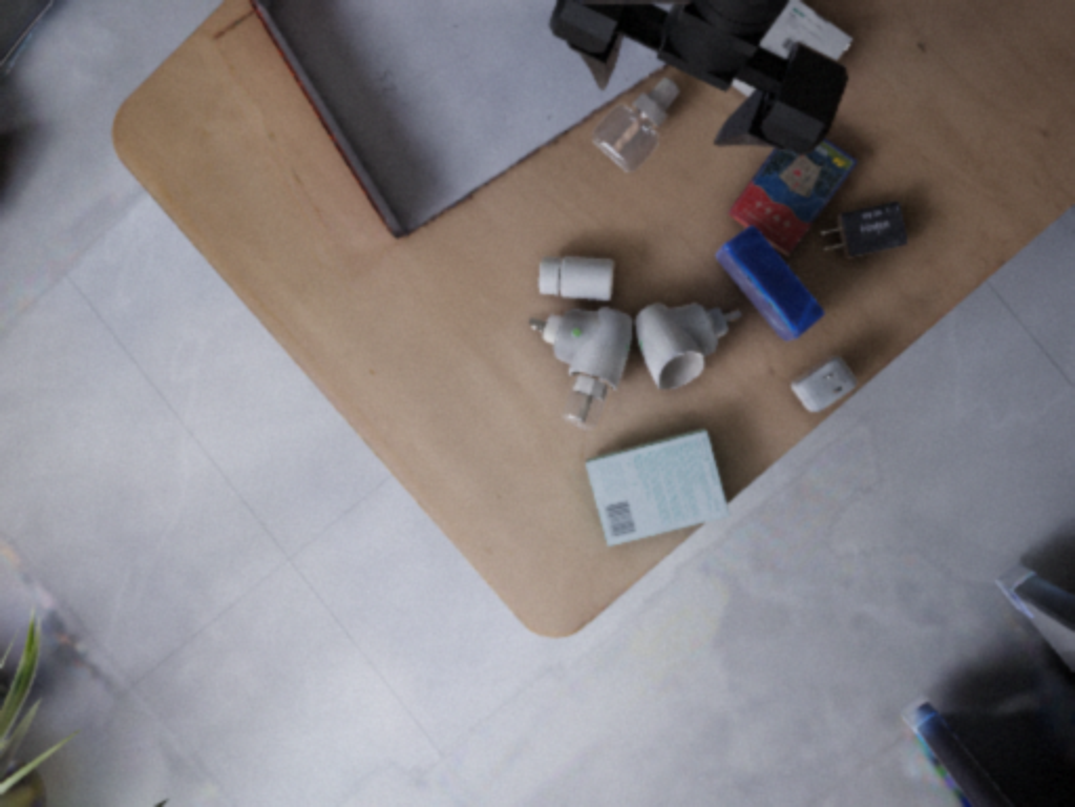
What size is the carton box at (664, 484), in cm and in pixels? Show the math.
Real size: about 10.0 cm
Endpoints: (596, 503), (718, 471)
Apparent size = sqrt((718 - 596)^2 + (503 - 471)^2) = 126 px
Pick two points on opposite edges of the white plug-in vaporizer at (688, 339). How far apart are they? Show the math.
Real size: about 6.2 cm
Endpoints: (688, 305), (688, 380)
Apparent size = 380 - 305 = 75 px
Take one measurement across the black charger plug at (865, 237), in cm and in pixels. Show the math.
Real size: about 3.5 cm
Endpoints: (859, 210), (869, 254)
Apparent size = sqrt((869 - 859)^2 + (254 - 210)^2) = 45 px
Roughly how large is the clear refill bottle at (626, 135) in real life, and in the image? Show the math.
Real size: about 4.7 cm
Endpoints: (606, 115), (648, 157)
Apparent size = sqrt((648 - 606)^2 + (157 - 115)^2) = 59 px
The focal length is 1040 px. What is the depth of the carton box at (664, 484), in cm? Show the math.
Distance from the camera = focal length * real size / apparent size = 1040 * 10.0 / 126 = 82.5 cm
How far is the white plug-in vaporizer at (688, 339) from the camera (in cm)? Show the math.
Distance from the camera = focal length * real size / apparent size = 1040 * 6.2 / 75 = 86.0 cm
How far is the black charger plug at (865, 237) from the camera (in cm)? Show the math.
Distance from the camera = focal length * real size / apparent size = 1040 * 3.5 / 45 = 80.9 cm
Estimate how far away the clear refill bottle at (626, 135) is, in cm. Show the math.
Distance from the camera = focal length * real size / apparent size = 1040 * 4.7 / 59 = 82.8 cm
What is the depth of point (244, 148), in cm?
88.1
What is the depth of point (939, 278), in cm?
82.7
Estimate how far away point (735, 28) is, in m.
0.583
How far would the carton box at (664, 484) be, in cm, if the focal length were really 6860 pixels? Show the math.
Distance from the camera = focal length * real size / apparent size = 6860 * 10.0 / 126 = 544.4 cm
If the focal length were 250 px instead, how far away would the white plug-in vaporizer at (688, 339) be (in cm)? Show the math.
Distance from the camera = focal length * real size / apparent size = 250 * 6.2 / 75 = 20.7 cm
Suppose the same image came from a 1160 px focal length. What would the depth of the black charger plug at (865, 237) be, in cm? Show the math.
Distance from the camera = focal length * real size / apparent size = 1160 * 3.5 / 45 = 90.2 cm
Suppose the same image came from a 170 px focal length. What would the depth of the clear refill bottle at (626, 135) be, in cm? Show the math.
Distance from the camera = focal length * real size / apparent size = 170 * 4.7 / 59 = 13.5 cm
